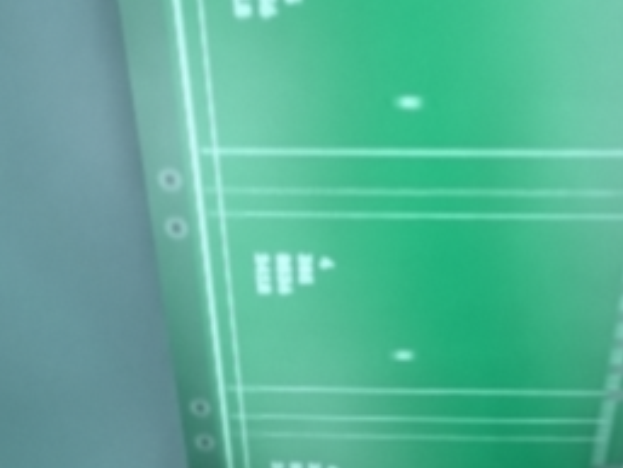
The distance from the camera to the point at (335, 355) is 10.3 centimeters.
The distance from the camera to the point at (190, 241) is 9.7 centimeters.
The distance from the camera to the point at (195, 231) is 9.6 centimeters.
